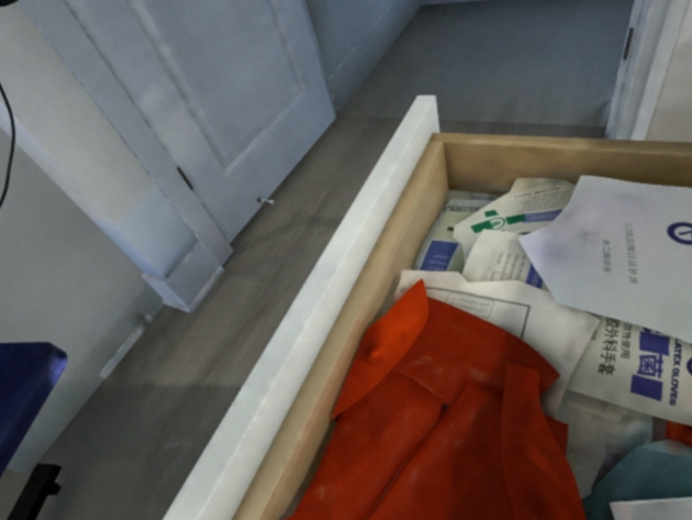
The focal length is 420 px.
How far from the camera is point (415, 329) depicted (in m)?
0.304

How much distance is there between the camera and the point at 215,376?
128.2cm

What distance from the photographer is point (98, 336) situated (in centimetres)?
133.8

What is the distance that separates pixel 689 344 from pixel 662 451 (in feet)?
0.232

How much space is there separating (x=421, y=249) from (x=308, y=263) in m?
1.120

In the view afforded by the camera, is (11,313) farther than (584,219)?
Yes

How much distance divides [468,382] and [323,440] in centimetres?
10.5

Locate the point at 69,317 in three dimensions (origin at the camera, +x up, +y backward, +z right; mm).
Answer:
(-166, -1248, -800)

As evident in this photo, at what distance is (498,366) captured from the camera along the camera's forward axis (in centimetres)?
27.2

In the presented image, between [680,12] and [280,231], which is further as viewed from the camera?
[280,231]

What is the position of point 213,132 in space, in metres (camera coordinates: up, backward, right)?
(0.430, -1.429, -0.444)

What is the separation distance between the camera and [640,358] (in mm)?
263

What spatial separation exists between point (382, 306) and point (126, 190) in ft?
3.632

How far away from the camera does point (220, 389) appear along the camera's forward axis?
4.095 feet

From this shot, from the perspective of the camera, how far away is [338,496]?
0.250 metres

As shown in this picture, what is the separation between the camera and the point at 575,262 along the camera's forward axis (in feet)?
0.972

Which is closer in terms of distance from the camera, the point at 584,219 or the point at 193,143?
the point at 584,219
